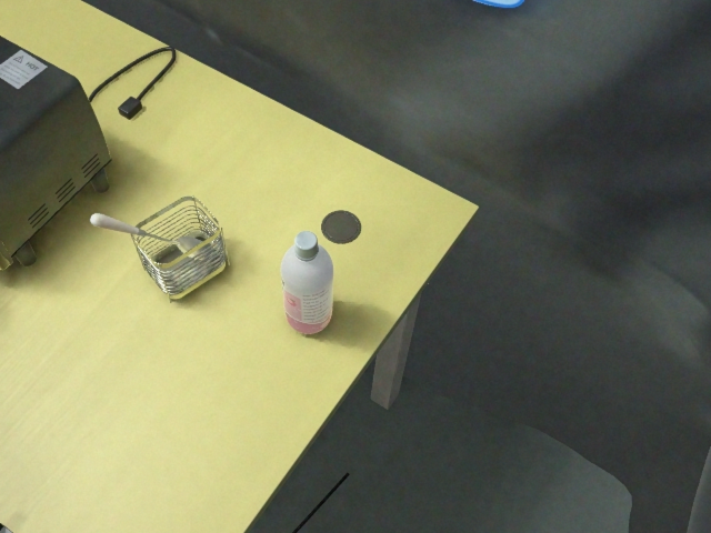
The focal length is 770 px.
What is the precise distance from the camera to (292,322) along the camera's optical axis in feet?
3.426

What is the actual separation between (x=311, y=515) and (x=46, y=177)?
95.5 cm

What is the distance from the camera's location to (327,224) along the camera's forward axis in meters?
1.163

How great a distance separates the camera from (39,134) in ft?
3.293

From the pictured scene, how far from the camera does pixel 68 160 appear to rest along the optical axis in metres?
1.070

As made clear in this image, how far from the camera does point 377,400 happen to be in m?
1.787

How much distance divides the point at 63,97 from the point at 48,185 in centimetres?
12.7

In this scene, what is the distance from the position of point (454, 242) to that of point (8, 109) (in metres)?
0.642

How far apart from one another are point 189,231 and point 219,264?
0.217 feet

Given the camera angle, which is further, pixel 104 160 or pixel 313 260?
pixel 104 160

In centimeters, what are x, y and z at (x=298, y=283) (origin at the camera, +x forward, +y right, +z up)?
(94.7, -7.0, -2.1)

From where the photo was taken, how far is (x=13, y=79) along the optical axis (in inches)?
39.99

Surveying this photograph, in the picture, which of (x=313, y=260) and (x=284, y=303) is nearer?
(x=313, y=260)

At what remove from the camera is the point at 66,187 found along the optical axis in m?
1.096

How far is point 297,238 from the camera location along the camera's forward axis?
916 millimetres

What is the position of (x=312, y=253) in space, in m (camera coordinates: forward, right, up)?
(0.921, -0.051, 0.015)

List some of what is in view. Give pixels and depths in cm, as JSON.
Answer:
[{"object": "silver wire basket", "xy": [174, 284], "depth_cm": 109.7}]
